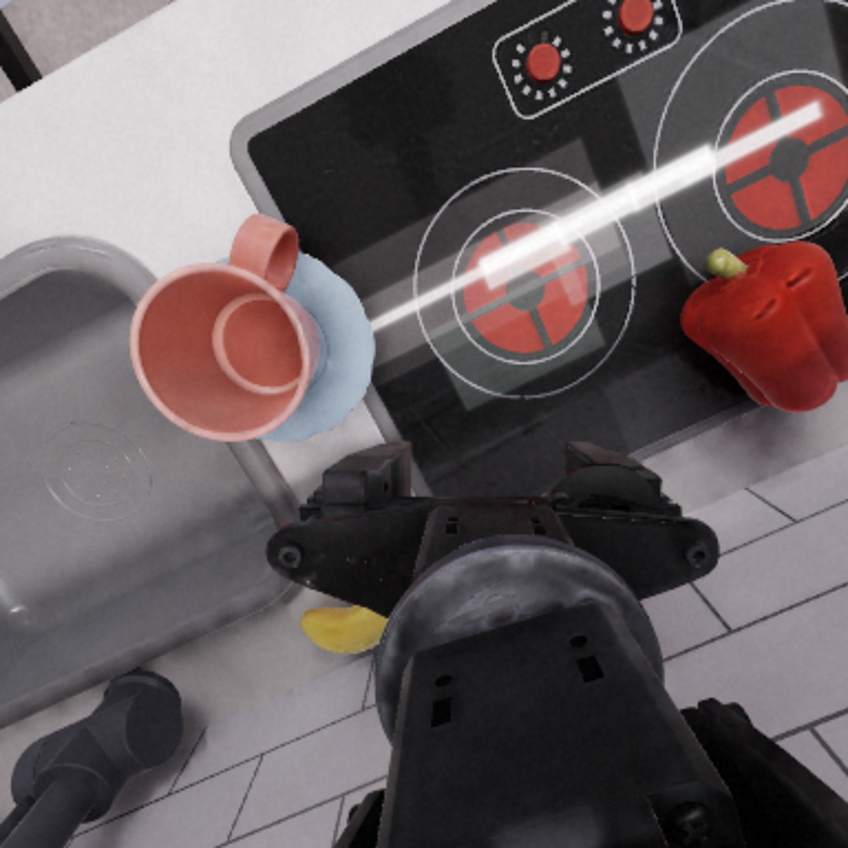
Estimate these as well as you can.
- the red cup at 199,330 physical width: 2.3 inches
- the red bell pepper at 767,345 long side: 2.7 inches
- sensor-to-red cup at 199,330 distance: 7.5 inches
